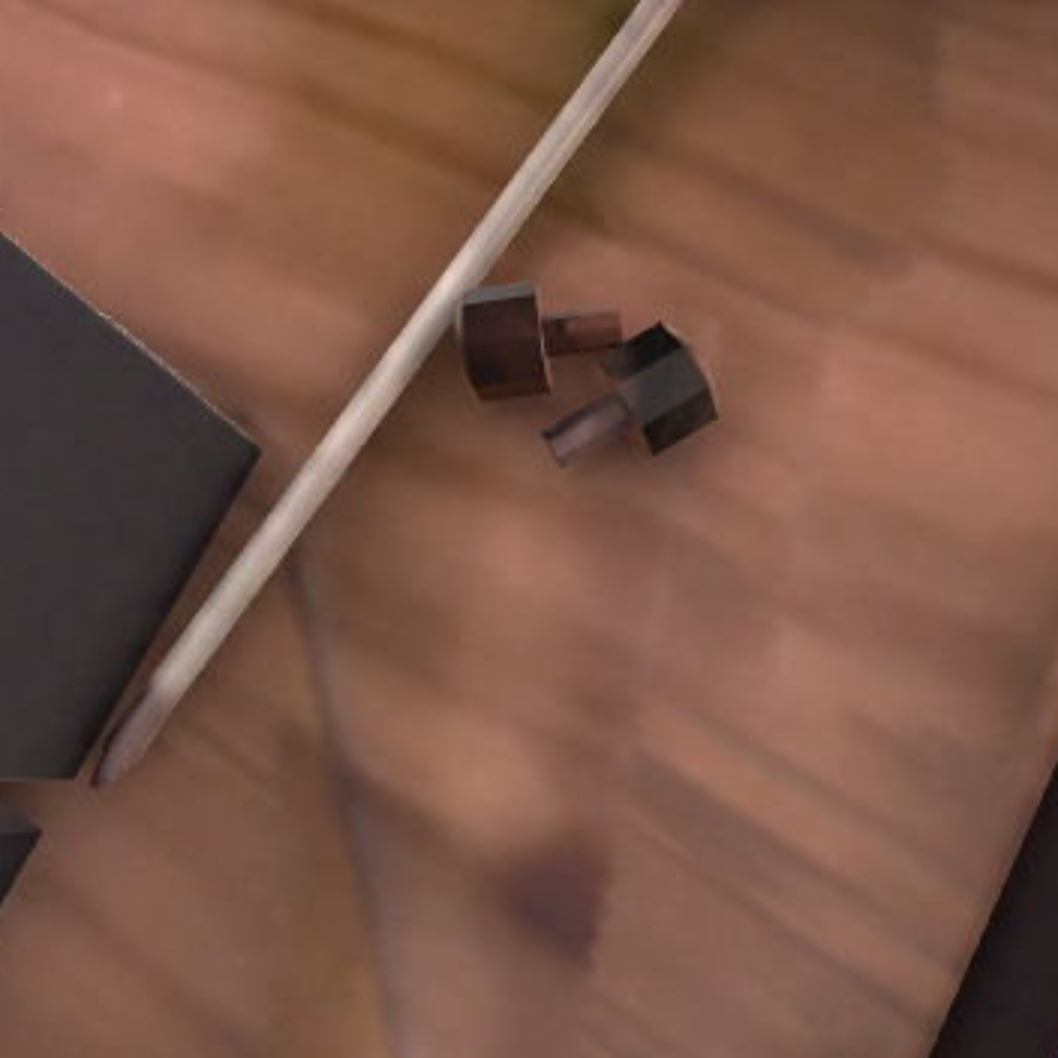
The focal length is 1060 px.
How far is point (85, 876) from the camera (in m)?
0.094
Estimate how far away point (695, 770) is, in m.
0.088
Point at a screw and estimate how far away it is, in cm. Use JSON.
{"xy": [500, 362], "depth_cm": 9.3}
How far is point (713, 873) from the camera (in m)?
0.085
